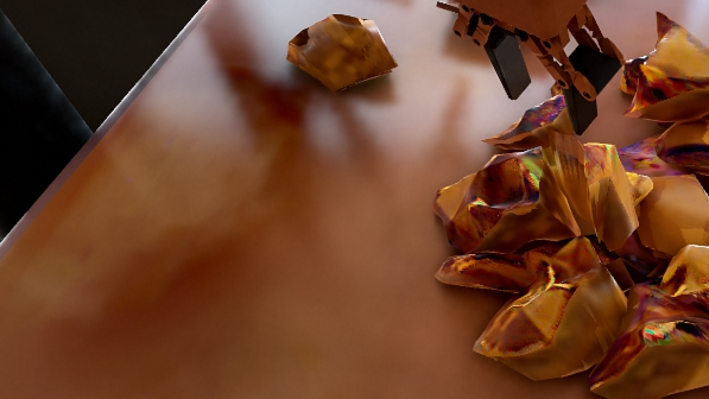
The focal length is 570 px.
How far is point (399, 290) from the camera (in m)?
0.377
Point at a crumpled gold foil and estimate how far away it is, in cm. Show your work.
Position in the image: (348, 44)
Opposite edges: (306, 72), (381, 33)
Span in pixels = √((381 - 306)² + (72 - 33)²) = 85 px
True span ≈ 7.9 cm
Distance from the camera = focal length · true span / span in pixels = 570 · 7.9 / 85 = 53.0 cm
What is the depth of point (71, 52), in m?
1.392
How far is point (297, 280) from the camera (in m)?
0.388
